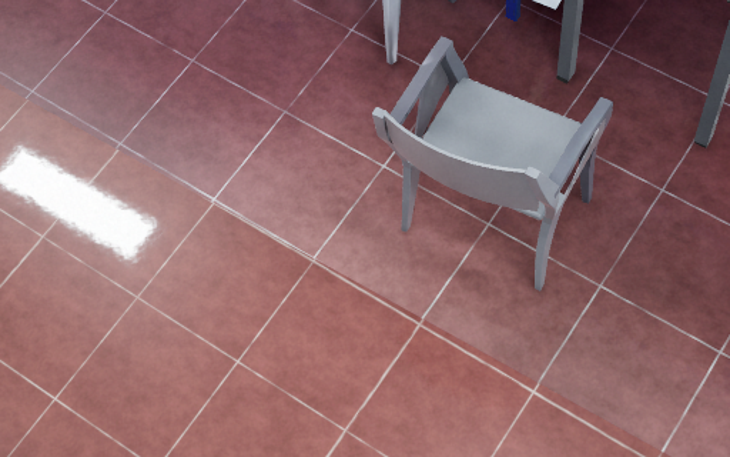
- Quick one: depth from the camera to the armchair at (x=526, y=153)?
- 3.56 metres
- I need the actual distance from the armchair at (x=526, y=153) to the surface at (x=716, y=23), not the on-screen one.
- 1.11 metres
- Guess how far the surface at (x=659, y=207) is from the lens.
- 3.93 metres
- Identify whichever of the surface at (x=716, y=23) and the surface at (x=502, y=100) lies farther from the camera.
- The surface at (x=716, y=23)
